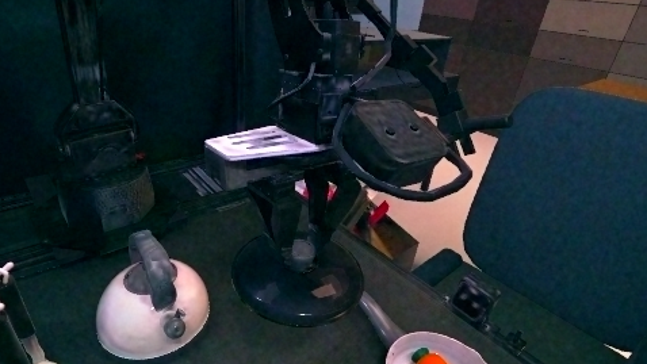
Input: I need the depth offset of the white kettle seen at (172, 307) relative to the kitchen utensil seen at (3, 333), please.
Output: 6.9 in
Input: Can you estimate how far the kitchen utensil seen at (3, 333) is from the black round lid seen at (333, 288)?
Output: 8.7 in
Input: Looking at this photo, what's the depth of the black round lid seen at (333, 288)?
Output: 12.1 in
Input: Determine whether the point at (466, 146) or the point at (322, 68) is closer to the camera.
Output: the point at (322, 68)
Input: At what distance from the camera does the point at (156, 134) appear?
Output: 30.9 in
Input: checking depth order, the point at (79, 344) or the point at (241, 77) nearer the camera?
Output: the point at (79, 344)
Input: Give an estimate of the distance between the point at (241, 77) and the white kettle seen at (172, 307).
Output: 21.2 in
Input: Which of the point at (95, 85) or the point at (395, 179) is the shorter distance from the camera?
Output: the point at (395, 179)
